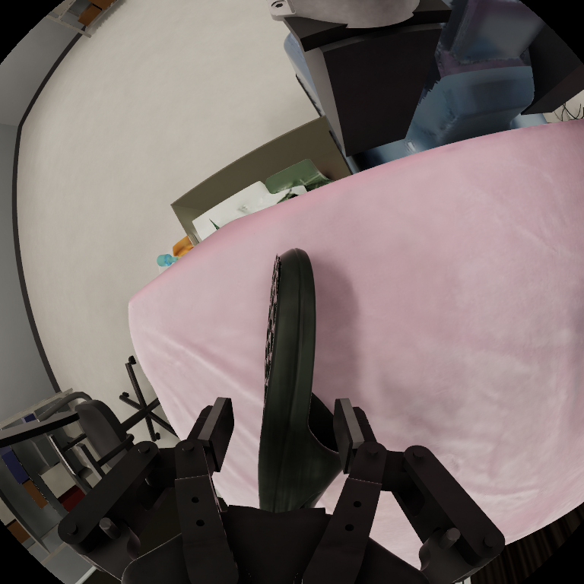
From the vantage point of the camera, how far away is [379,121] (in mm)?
346

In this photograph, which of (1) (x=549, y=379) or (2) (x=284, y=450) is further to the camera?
(1) (x=549, y=379)

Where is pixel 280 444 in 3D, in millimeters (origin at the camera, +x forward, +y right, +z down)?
(138, -7, 94)

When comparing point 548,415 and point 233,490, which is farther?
point 233,490

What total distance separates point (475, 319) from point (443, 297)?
1.48 inches

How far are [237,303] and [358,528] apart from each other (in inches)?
8.04

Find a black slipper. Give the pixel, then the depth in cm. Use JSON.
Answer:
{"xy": [290, 407], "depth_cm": 13.8}

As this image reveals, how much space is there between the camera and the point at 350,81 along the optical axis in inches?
8.91

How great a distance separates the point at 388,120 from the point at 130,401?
1837 millimetres

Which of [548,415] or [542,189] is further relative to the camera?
[548,415]

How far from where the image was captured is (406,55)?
0.586 feet

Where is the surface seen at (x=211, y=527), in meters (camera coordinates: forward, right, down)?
(0.046, -0.022, 0.064)

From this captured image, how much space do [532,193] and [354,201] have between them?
6.70 inches

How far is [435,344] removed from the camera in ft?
0.626

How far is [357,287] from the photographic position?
0.657 ft

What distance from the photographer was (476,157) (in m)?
0.153

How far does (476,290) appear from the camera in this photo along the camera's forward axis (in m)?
0.173

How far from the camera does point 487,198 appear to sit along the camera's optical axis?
15.7cm
